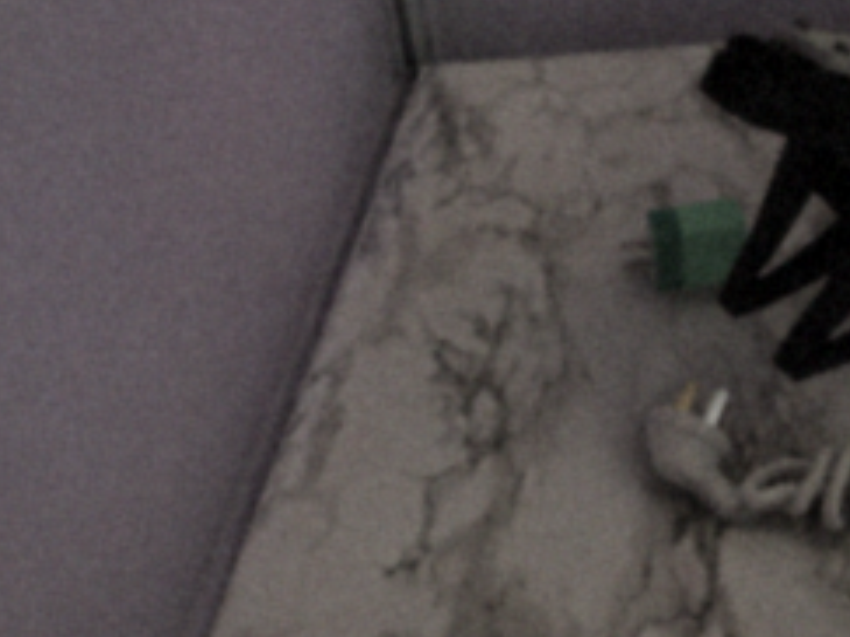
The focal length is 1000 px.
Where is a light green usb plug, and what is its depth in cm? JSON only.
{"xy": [676, 253], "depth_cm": 50.9}
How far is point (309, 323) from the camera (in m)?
0.587
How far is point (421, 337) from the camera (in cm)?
54.4
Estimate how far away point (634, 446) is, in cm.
45.6
